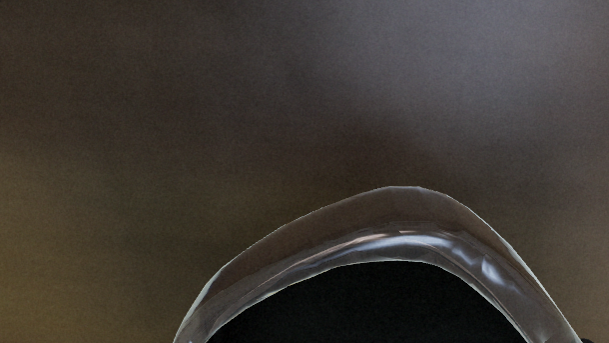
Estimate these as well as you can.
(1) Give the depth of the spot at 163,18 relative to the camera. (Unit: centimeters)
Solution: 11.6 cm
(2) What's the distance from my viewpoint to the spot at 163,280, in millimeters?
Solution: 144 mm
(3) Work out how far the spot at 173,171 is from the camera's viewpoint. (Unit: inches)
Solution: 5.1 in
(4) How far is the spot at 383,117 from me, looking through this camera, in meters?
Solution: 0.120 m
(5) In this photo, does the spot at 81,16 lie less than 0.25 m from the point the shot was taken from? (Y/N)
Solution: Y
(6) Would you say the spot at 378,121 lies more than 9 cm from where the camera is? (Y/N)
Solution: Y
